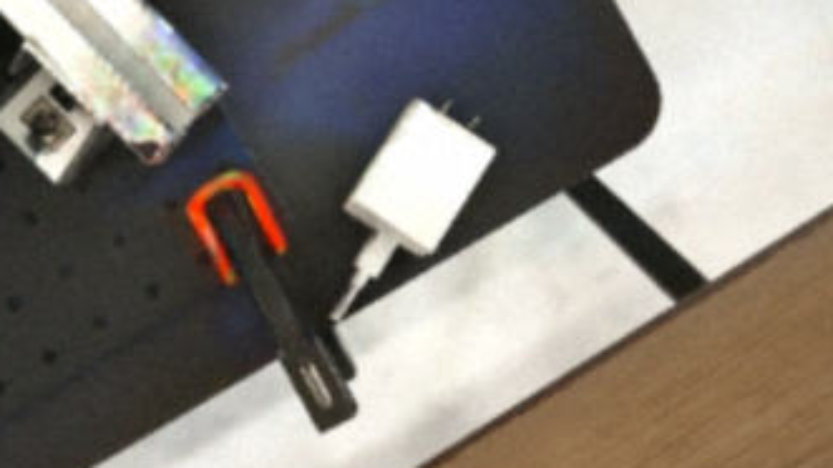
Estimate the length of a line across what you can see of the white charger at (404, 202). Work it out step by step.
Real size ≈ 8.8 cm
Opposite edges: (332, 316), (455, 123)
Apparent size = √((455 - 332)² + (316 - 123)²) = 229 px
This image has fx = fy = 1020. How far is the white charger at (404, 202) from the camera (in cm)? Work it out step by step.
Distance from the camera = focal length · real size / apparent size = 1020 · 8.8 / 229 = 39.2 cm
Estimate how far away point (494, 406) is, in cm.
116.6
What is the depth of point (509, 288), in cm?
114.6
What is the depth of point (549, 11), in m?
0.41
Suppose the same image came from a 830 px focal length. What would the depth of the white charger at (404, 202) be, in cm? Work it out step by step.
Distance from the camera = focal length · real size / apparent size = 830 · 8.8 / 229 = 31.9 cm
